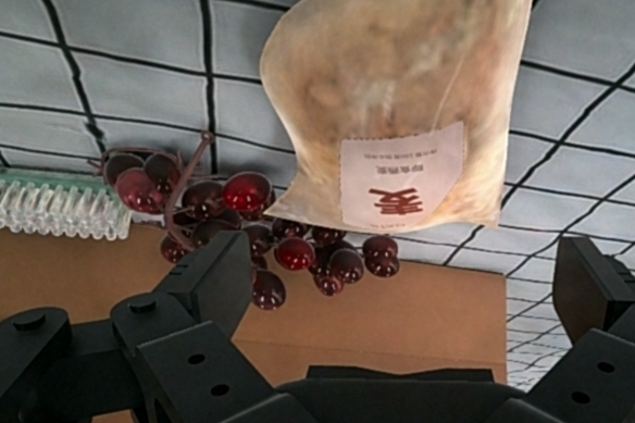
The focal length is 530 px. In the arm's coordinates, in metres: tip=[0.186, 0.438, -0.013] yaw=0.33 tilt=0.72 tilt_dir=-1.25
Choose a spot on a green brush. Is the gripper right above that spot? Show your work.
Green brush: pixel (19, 196)
Where the gripper would land: (403, 191)
Gap right in the image ~ -0.183 m
Gap up in the image ~ -0.075 m
Image right, in the arm's axes = (cos(yaw), sin(yaw)) = (cos(0.33), sin(0.33)) = (0.946, 0.324)
Image up, in the arm's axes = (-sin(yaw), cos(yaw)) = (-0.324, 0.946)
Move = gap right * image right + gap up * image up = -0.183 * (0.946, 0.324) + (-0.075) * (-0.324, 0.946) = (-0.149, -0.130) m
New position = tip + move = (0.186, 0.438) + (-0.149, -0.130) = (0.037, 0.308) m
Length of the move = sqrt((-0.149)**2 + (-0.130)**2) = 0.198 m
Lined up (within 0.02 m)? 0.198 >= 0.02, so no
